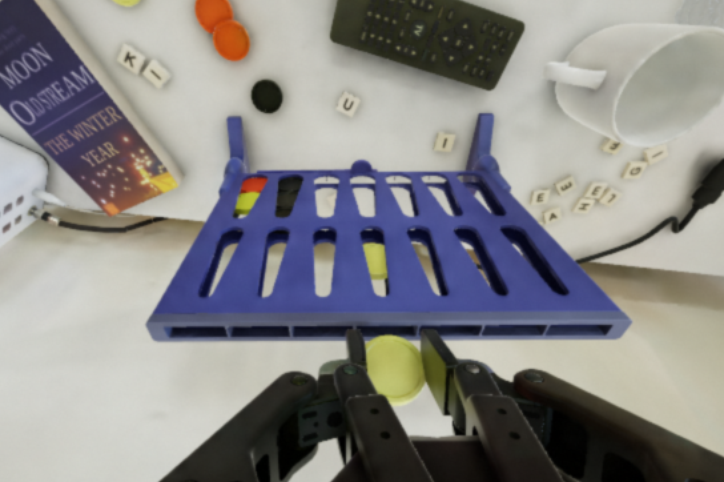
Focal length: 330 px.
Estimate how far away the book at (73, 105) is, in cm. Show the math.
Actual size ≈ 10.4 cm
Endpoints: (33, 138), (110, 76)
Size in the image = √((110 − 33)² + (138 − 76)²) = 99 px
Distance = focal length × actual size / size in the image = 330 × 10.4 / 99 = 34.7 cm
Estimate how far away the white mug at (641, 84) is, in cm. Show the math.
Actual size ≈ 9.1 cm
Endpoints: (641, 24), (641, 147)
Size in the image = 147 − 24 = 123 px
Distance = focal length × actual size / size in the image = 330 × 9.1 / 123 = 24.4 cm
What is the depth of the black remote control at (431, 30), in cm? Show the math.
Actual size ≈ 15.8 cm
Endpoints: (336, 1), (510, 55)
Size in the image = √((510 − 336)² + (55 − 1)²) = 182 px
Distance = focal length × actual size / size in the image = 330 × 15.8 / 182 = 28.6 cm
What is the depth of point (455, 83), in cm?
33.2
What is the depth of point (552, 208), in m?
0.412
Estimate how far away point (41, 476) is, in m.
0.235
